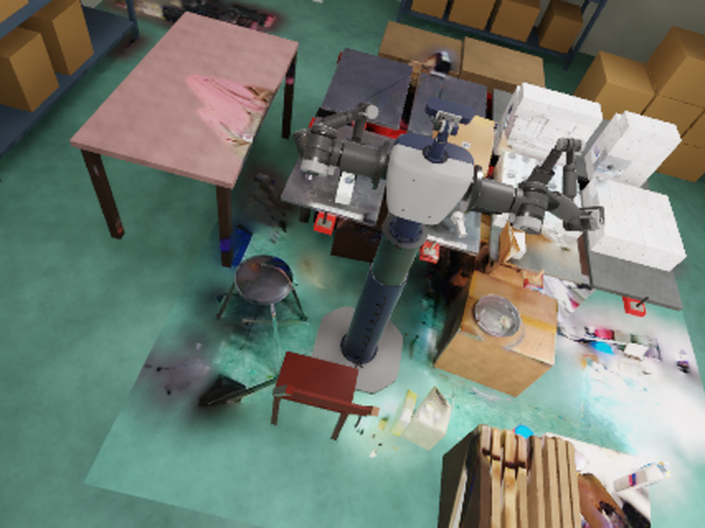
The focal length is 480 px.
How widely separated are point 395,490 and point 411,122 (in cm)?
194.0

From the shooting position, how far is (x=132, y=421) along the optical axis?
2.320 metres

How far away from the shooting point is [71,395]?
2344 millimetres

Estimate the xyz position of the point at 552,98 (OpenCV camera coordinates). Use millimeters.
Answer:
(1011, -839, 2420)

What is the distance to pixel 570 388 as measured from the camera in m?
2.832

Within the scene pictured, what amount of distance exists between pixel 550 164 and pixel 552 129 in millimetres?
576

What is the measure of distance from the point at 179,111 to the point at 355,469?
2054 millimetres

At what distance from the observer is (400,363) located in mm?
2740

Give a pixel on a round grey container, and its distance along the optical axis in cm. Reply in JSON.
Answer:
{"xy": [486, 304], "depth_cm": 250.6}

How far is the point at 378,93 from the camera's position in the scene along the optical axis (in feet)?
9.287

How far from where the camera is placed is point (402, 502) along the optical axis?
2306mm

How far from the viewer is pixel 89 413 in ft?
7.578

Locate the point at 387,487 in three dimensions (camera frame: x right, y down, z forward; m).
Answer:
(0.169, 1.086, 2.335)

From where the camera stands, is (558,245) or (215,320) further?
(215,320)

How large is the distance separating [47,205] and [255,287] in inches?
62.23

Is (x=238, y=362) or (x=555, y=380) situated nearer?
(x=238, y=362)

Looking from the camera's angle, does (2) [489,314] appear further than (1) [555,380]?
No

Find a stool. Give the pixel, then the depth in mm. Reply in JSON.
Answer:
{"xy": [255, 282], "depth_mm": 2395}

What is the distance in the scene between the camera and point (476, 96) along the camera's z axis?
9.809 ft
